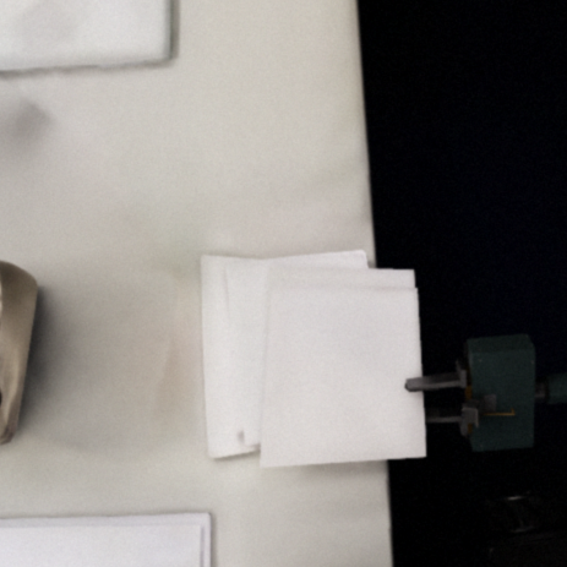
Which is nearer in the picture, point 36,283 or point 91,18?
point 36,283

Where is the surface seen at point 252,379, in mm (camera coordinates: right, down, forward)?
(-38, 129, 1146)

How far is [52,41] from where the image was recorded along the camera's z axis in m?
1.315

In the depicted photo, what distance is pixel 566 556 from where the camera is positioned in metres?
1.567

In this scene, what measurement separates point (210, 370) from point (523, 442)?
1.452ft

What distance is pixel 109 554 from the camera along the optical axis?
116.3 cm

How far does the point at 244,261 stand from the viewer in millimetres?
1221

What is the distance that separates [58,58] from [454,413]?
2.588ft

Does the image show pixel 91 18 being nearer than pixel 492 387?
No

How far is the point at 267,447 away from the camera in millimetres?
1119

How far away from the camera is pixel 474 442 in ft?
3.666

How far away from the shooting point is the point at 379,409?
44.01 inches

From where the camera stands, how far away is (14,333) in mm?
1095

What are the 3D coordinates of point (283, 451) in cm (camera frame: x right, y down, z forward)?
(0.3, 22.1, 111.7)

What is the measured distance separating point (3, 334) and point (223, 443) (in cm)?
32.4

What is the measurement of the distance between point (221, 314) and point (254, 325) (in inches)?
2.76

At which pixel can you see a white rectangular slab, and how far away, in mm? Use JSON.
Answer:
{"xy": [327, 413], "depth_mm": 1122}
